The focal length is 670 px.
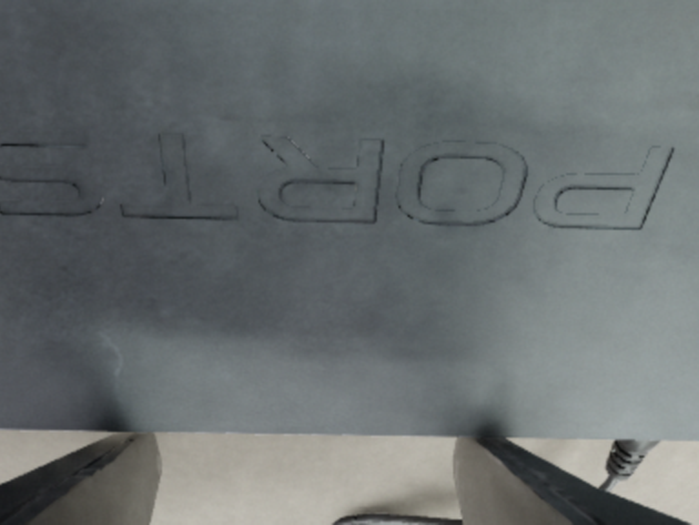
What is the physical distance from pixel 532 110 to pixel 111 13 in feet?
0.15

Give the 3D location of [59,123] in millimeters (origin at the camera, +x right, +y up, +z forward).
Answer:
(-32, 15, 73)

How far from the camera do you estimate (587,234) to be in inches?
3.38

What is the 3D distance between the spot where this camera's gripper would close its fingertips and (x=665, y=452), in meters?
0.10

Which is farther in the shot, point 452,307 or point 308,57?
point 452,307

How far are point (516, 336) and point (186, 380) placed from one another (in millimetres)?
49

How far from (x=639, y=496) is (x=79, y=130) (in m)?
0.16

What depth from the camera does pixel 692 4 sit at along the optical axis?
0.224 ft

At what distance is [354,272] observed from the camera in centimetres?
8.8

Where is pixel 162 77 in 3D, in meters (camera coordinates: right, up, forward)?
(-0.020, 0.020, 0.070)

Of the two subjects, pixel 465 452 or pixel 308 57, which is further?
pixel 465 452

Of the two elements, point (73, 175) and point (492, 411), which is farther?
point (492, 411)

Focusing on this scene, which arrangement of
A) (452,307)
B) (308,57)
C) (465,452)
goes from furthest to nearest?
1. (465,452)
2. (452,307)
3. (308,57)

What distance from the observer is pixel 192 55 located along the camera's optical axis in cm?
6.9

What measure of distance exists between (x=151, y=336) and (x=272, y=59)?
4.5cm

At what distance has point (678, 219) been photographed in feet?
0.28

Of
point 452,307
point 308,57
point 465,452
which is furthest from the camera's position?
point 465,452

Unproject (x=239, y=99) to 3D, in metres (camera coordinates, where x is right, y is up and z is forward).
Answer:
(-0.012, 0.018, 0.072)

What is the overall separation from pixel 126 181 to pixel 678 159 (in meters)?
0.07

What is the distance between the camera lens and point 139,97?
7.1cm

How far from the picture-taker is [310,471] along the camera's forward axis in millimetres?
161

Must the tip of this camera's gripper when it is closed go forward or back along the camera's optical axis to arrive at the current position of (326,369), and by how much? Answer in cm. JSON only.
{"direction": "back", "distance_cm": 1.9}

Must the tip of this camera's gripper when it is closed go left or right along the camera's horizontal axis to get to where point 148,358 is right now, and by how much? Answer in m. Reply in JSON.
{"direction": "left", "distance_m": 0.021}

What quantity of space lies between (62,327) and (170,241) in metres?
0.02

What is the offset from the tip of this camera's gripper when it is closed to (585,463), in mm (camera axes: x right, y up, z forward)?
(65, -20, 44)

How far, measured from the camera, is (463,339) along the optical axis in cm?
9.7

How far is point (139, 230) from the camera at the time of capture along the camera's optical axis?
0.08m
